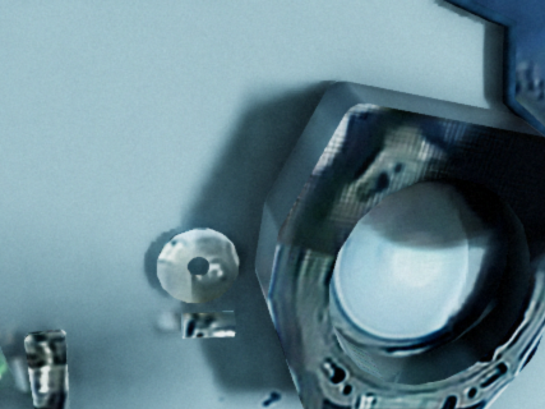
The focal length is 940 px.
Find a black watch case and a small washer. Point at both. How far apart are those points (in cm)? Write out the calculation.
Black watch case: at (383, 231), depth ≈ 12.9 cm
Small washer: at (201, 292), depth ≈ 12.7 cm
Difference in the image plane ≈ 2.6 cm
Depth difference = 12.9 - 12.7 = 0.2 cm
Distance = sqrt(difference in the image plane^2 + depth difference^2) = sqrt(2.6^2 + 0.2^2) = 2.6 cm
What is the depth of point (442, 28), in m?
0.124
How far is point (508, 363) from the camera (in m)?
0.135
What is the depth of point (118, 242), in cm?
12.3
